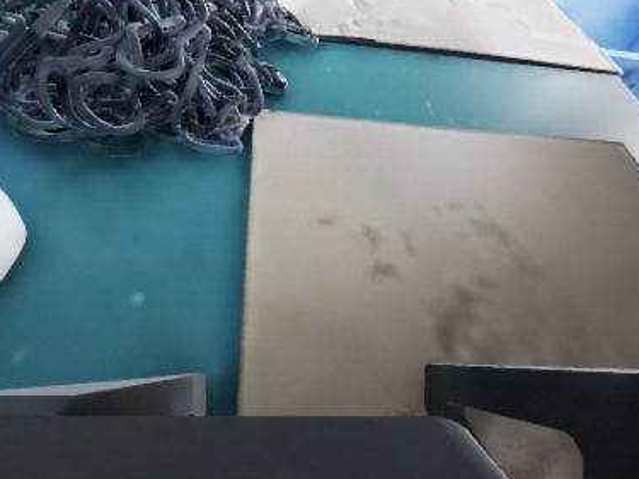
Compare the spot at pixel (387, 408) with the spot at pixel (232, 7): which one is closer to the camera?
The spot at pixel (387, 408) is the nearer one.
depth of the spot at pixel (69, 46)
Maybe 16.8 cm.
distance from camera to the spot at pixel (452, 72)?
Approximately 27.1 cm.
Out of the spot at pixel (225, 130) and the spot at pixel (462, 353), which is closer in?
Should be the spot at pixel (462, 353).
